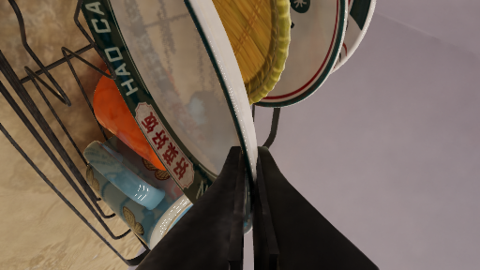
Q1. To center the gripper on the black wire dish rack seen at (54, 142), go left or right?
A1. Left, no doubt.

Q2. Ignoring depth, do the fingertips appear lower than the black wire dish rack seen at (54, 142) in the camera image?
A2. Yes.

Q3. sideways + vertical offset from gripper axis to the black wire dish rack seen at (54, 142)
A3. Move 0.155 metres to the left and 0.038 metres down.

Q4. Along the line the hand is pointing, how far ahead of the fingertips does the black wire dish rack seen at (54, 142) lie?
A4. Looks like 0.124 metres.

